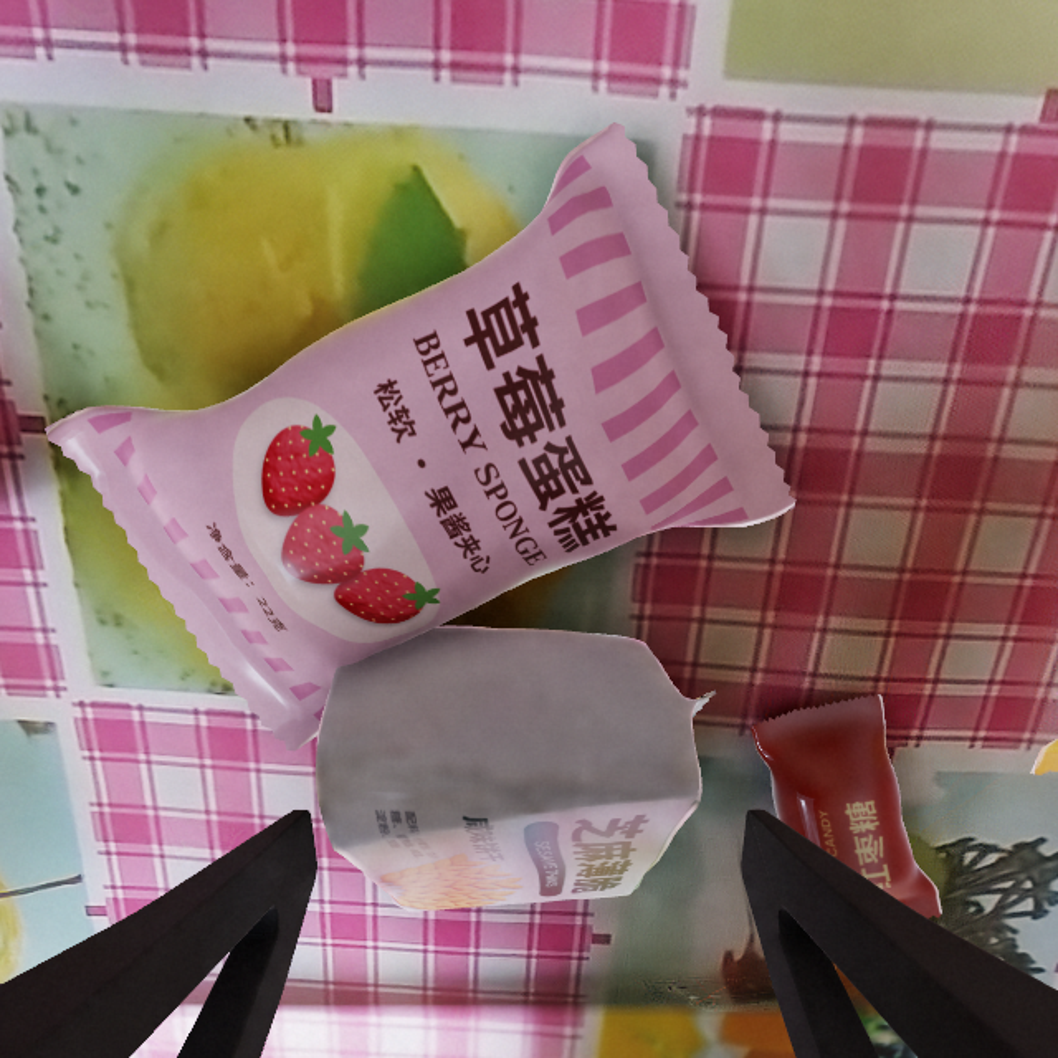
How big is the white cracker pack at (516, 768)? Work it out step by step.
Real span: about 5.3 cm
Endpoints: (316, 768), (699, 768)
Span in the image = 699 - 316 = 383 px
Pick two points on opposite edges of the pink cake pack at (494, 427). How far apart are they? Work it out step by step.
Real span: about 10.3 cm
Endpoints: (170, 601), (709, 312)
Span in the image = sqrt((709 - 170)^2 + (601 - 312)^2) = 612 px
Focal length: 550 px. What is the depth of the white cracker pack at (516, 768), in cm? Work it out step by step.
Depth = focal length * real span / span in the image = 550 * 5.3 / 383 = 7.6 cm
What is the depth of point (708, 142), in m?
0.10
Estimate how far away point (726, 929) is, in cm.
14.3
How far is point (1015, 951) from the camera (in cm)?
14.4
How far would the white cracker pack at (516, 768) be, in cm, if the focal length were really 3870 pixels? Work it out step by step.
Depth = focal length * real span / span in the image = 3870 * 5.3 / 383 = 53.6 cm
